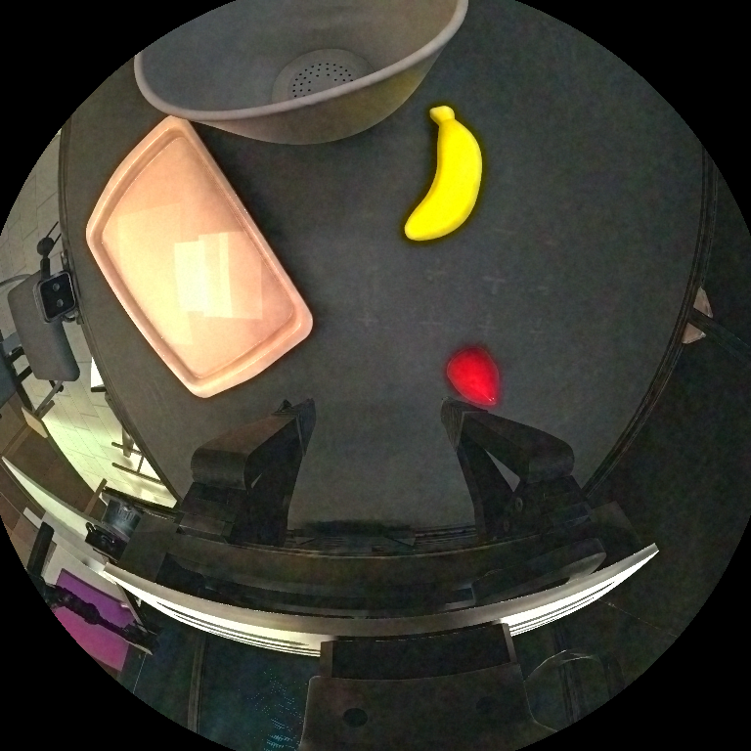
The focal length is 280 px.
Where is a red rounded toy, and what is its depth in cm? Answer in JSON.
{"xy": [471, 375], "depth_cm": 20.0}
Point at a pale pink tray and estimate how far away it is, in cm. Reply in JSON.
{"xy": [140, 239], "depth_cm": 15.0}
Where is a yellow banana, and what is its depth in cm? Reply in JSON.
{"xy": [455, 194], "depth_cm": 13.0}
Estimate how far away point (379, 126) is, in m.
0.129
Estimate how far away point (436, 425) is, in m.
0.270
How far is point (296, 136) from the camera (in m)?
0.082
